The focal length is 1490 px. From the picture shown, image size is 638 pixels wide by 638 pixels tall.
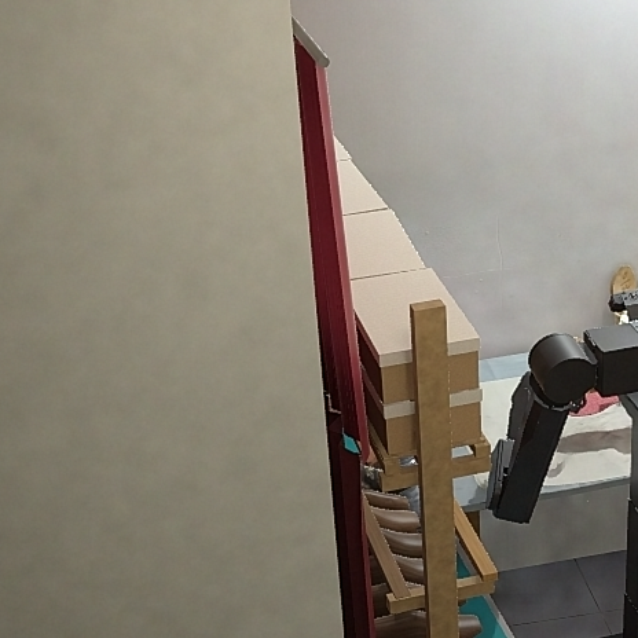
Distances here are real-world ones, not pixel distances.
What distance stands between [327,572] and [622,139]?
5.845ft

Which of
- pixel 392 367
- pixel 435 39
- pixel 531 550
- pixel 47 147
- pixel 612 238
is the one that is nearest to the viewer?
pixel 47 147

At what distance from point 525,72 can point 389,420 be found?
1504mm

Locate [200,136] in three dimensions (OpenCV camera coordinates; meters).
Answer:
(-0.184, -0.281, 2.301)

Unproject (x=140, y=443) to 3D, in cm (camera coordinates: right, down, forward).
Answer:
(-30.1, 21.0, 251.0)

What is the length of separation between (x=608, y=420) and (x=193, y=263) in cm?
179.8

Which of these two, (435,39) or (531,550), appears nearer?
(435,39)

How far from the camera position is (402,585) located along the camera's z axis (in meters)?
2.862

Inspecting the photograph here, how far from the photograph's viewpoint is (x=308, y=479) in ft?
8.588

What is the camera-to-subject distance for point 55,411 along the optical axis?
244.9cm

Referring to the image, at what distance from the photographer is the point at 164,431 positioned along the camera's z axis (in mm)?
2510

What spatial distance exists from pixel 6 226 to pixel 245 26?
477mm

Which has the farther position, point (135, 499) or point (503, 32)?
point (503, 32)

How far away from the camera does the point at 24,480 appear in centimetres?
249.1

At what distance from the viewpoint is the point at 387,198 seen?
12.955ft

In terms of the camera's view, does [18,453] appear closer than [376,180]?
Yes

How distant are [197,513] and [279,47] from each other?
836 mm

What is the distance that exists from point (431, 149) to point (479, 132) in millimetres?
134

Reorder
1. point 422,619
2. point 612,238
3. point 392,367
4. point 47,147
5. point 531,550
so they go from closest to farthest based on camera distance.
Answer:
point 47,147
point 392,367
point 422,619
point 612,238
point 531,550

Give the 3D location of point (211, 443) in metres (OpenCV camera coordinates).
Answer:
(-0.185, 0.213, 2.541)

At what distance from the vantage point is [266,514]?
2630 millimetres

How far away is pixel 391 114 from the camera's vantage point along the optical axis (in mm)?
3846

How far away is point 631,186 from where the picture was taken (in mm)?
4064
